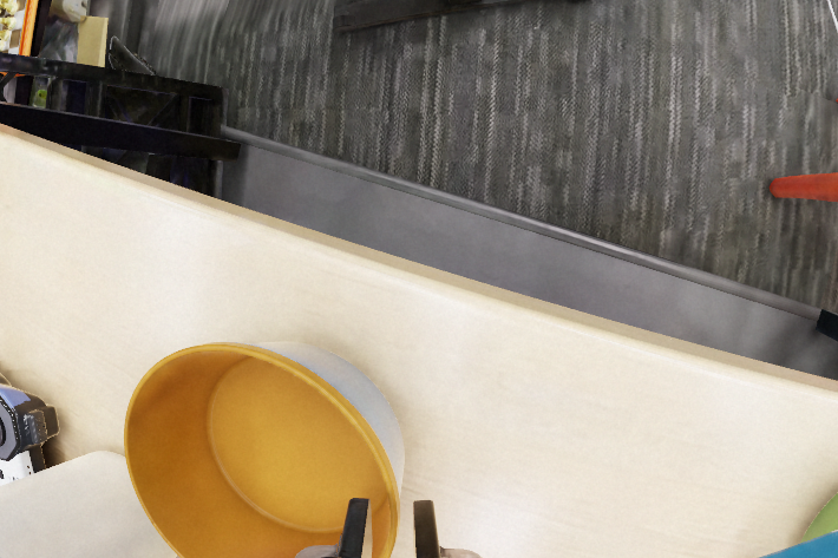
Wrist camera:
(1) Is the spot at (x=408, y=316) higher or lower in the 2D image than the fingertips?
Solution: Higher
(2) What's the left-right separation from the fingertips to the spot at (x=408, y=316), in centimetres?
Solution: 0.6 centimeters right
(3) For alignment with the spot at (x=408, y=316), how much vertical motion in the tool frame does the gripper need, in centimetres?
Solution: 5.7 centimeters up
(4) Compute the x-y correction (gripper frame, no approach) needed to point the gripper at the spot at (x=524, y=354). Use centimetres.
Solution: 5.3 centimeters right, 4.3 centimeters up
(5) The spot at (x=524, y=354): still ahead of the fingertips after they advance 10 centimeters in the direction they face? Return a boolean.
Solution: False
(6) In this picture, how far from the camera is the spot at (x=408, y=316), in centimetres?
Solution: 23.3 centimeters
